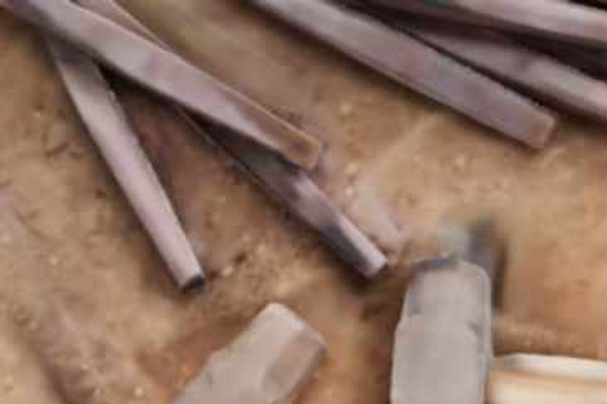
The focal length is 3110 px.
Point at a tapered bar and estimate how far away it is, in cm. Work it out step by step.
Position in the image: (85, 88)
Edges: (107, 163), (140, 145)
Apparent size = sqrt((140 - 107)**2 + (163 - 145)**2) = 38 px
Real size ~ 1.8 cm
Distance = focal length * real size / apparent size = 3110 * 1.8 / 38 = 147.3 cm
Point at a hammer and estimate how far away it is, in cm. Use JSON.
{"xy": [251, 394], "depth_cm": 139.5}
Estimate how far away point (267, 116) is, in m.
1.441
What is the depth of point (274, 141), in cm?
143.8
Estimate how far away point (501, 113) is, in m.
1.449
